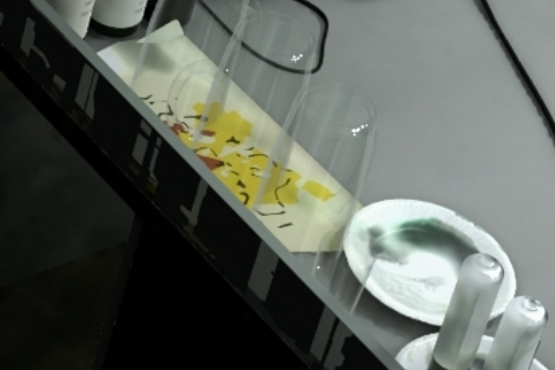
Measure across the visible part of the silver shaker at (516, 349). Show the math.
Actual span ≈ 5.1 cm
Edge pixels: (493, 340), (533, 356)
Apparent span = √((533 - 493)² + (356 - 340)²) = 43 px
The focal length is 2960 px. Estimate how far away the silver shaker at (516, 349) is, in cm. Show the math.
Depth = focal length × actual span / apparent span = 2960 × 5.1 / 43 = 351.1 cm
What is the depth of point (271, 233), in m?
3.64
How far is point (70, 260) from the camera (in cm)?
502.8
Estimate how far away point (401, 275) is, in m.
3.79
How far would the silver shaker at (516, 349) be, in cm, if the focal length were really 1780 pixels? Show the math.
Depth = focal length × actual span / apparent span = 1780 × 5.1 / 43 = 211.1 cm
